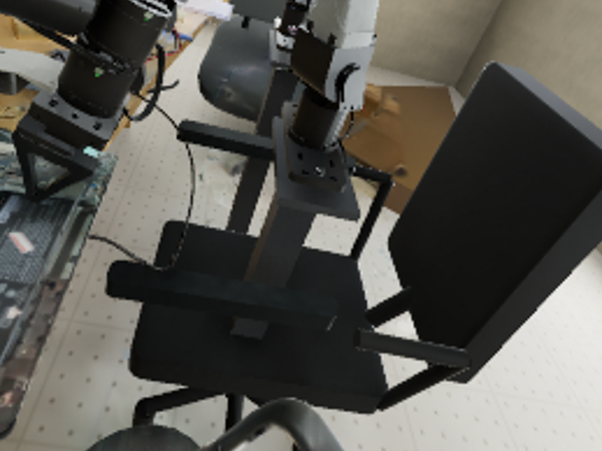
Give me the range from the camera to point [129, 180].
Options: 1.7 meters | 0.8 meters
1.7 meters
Give me the range from the camera to point [493, 412].
Options: 1.4 meters | 2.6 meters
1.4 meters
Give me the range from the camera to point [403, 224].
Options: 1.0 meters | 0.5 meters
1.0 meters
